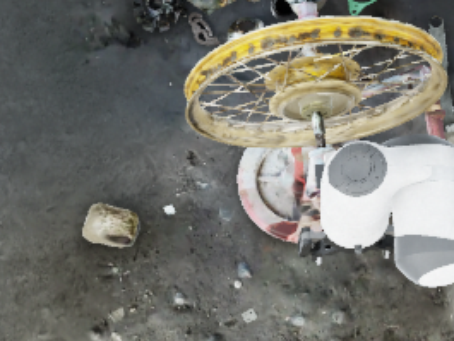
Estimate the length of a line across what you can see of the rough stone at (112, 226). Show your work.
True span ≈ 9.1 cm
Endpoints: (85, 219), (138, 233)
Span in the image = √((138 − 85)² + (233 − 219)²) = 55 px
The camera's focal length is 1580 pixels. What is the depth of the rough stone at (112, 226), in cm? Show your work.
Depth = focal length × true span ÷ span in the image = 1580 × 9.1 ÷ 55 = 261.4 cm
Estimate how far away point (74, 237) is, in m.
2.66
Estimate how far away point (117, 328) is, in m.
2.60
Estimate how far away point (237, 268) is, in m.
2.60
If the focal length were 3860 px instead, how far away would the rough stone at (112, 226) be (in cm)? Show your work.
Depth = focal length × true span ÷ span in the image = 3860 × 9.1 ÷ 55 = 638.7 cm
